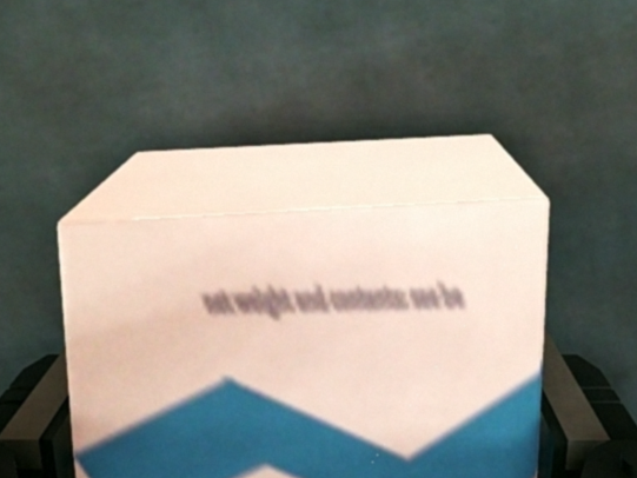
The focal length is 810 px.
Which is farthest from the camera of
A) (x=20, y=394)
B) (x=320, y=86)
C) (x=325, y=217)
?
(x=320, y=86)

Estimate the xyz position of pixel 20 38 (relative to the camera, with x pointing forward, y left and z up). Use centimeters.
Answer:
(13.5, 4.8, 3.3)

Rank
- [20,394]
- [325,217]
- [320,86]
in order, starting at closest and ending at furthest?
[325,217], [20,394], [320,86]

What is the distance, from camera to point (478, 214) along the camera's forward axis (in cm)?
9.2

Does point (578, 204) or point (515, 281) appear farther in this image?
point (578, 204)

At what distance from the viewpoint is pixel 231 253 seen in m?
0.094

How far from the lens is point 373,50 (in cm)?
13.4

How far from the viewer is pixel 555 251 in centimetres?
14.3

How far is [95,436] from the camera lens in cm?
10.3

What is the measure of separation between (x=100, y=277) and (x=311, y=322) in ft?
0.083

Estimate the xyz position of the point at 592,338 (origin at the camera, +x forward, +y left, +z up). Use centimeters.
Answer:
(14.8, -5.1, -1.8)

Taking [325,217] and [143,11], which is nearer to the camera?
[325,217]

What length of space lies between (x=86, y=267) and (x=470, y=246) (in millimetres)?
45

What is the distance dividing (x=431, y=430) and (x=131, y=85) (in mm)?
76

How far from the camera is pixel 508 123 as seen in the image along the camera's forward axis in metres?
0.137

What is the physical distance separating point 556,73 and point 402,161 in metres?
0.039

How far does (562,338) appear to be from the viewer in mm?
149

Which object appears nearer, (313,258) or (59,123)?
(313,258)

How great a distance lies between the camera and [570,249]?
14.3 centimetres

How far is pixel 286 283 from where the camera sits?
0.313 ft

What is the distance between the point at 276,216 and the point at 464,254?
0.022 meters

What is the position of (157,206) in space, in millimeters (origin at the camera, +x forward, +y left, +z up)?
(97, 19, 4)
